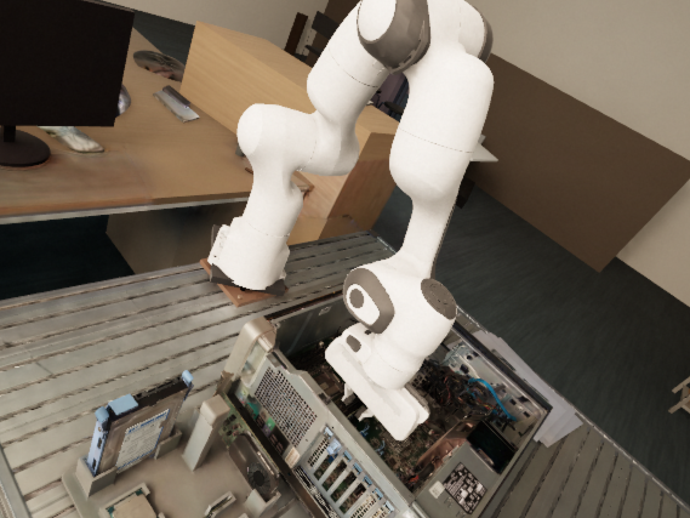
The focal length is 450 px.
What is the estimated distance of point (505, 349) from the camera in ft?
4.292

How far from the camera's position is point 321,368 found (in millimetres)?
895

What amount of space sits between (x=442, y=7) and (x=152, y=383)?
704 millimetres

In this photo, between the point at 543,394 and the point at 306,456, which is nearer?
the point at 306,456

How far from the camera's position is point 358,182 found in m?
1.787

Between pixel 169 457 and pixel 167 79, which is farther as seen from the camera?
pixel 167 79

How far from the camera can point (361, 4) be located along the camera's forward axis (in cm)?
58.3

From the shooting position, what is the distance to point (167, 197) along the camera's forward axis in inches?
51.38

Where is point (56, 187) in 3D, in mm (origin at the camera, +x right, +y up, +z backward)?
(-742, 184, -1120)

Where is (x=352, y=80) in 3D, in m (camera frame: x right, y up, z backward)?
(0.011, 0.284, -0.713)

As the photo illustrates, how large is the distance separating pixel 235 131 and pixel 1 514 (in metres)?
1.624

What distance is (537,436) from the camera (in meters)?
1.061

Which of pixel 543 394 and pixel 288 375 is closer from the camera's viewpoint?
pixel 288 375

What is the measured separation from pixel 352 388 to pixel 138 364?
1.210 ft

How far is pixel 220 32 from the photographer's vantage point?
1833mm

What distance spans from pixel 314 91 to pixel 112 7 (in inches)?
28.43

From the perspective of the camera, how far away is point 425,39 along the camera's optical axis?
55.3 centimetres
